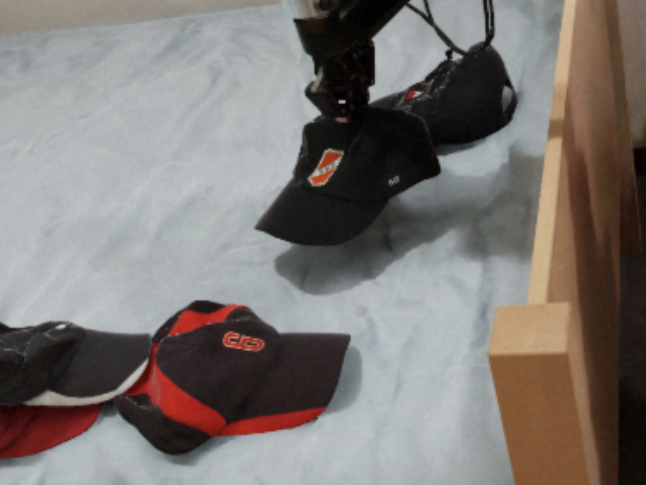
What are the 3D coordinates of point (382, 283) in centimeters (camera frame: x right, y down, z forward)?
(7.3, 5.0, 123.2)

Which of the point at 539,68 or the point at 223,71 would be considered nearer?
the point at 539,68

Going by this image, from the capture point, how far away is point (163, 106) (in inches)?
73.24

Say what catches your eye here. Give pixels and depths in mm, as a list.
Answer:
- black cap (367, 163): 1254 mm

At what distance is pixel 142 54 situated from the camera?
2.141 meters

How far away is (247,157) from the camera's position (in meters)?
1.627

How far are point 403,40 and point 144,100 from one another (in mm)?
495

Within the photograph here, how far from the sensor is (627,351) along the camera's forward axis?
2.198m

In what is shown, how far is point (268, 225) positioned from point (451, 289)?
25.0 cm

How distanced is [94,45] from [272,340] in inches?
53.14

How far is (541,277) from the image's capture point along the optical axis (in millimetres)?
884

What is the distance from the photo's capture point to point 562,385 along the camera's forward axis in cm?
78.6

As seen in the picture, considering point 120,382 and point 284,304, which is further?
point 284,304

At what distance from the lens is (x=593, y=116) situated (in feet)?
5.163

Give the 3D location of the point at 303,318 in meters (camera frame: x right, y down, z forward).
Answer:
(-0.023, 0.091, 1.232)

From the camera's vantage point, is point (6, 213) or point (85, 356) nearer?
point (85, 356)

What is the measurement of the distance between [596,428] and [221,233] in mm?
584

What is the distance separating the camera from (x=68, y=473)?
1.110 meters
